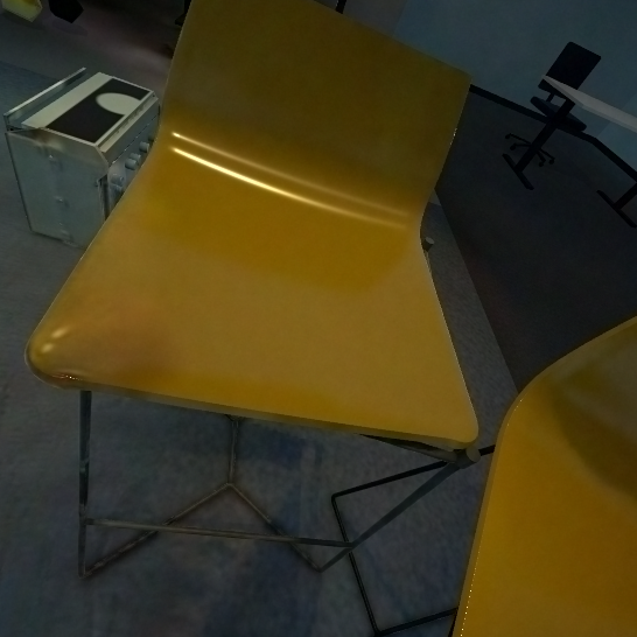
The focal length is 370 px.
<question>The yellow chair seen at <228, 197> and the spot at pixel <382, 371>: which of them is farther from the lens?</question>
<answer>the yellow chair seen at <228, 197></answer>
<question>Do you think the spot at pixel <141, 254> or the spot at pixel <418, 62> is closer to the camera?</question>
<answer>the spot at pixel <141, 254></answer>
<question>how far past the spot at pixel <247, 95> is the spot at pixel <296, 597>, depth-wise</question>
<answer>37.5 cm</answer>
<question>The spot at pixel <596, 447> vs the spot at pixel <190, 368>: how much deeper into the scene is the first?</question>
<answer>7.4 cm</answer>
